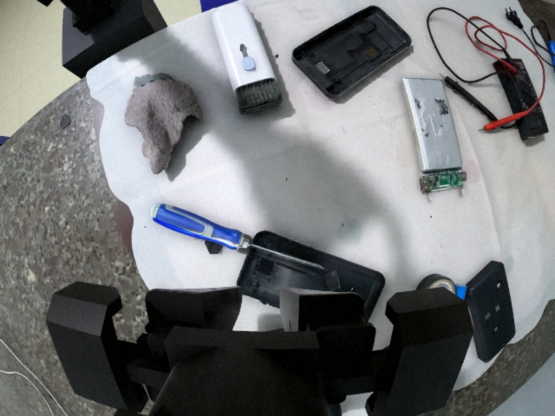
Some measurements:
| extra camera distance the silver pouch battery at 427,133 compared to the spot at pixel 72,315 | 17.0 cm |
| the blue screwdriver at 200,225 depth (from camera) | 23.3 cm |
| direct distance the spot at pixel 72,315–the black plastic casing at 360,35 | 35.3 cm |
